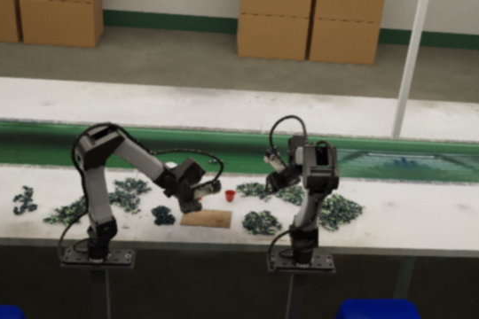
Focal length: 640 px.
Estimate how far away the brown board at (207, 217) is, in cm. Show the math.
True size ~ 16.7 cm
Endpoints: (181, 216), (231, 219)
Size in pixels = sqrt((231 - 181)**2 + (219 - 216)**2) = 50 px
Depth = focal length * true size / size in pixels = 640 * 16.7 / 50 = 213.8 cm
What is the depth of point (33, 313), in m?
2.701
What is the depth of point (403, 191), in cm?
243.8
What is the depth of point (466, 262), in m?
3.291
